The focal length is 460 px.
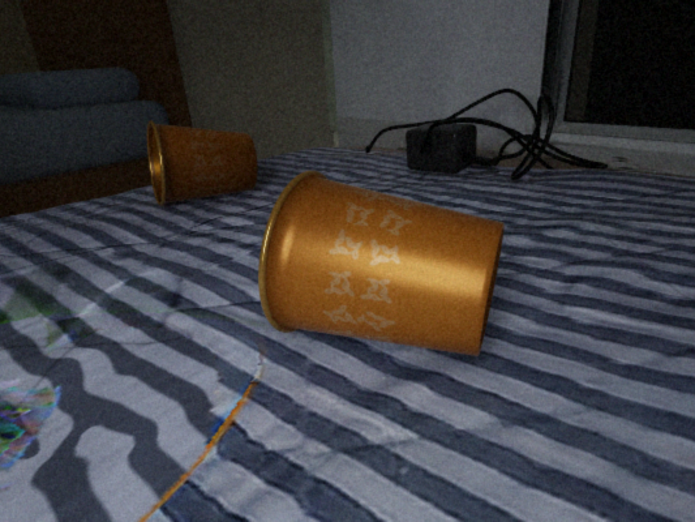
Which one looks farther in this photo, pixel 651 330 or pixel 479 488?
pixel 651 330

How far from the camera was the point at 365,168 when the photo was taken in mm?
493

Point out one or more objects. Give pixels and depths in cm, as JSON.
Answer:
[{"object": "orange-brown paper cup", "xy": [185, 159], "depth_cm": 38.4}]

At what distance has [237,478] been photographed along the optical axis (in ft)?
0.46

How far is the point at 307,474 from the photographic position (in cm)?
13.7

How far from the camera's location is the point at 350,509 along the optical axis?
0.404 ft

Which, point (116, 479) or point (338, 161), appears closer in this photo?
point (116, 479)

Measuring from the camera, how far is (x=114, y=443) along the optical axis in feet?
0.52

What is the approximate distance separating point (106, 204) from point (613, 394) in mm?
441

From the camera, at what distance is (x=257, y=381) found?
0.18 m

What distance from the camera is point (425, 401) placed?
0.536 ft

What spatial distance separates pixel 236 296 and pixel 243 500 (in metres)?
0.13

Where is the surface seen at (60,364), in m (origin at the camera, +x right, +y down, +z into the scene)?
(-0.124, 0.045, 0.206)

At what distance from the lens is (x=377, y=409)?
16.2cm

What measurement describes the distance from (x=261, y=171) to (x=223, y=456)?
420 millimetres

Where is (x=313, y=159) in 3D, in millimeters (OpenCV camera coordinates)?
(-40, -122, 559)

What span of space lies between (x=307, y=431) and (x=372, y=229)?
7.3 cm

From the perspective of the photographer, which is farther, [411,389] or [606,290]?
[606,290]
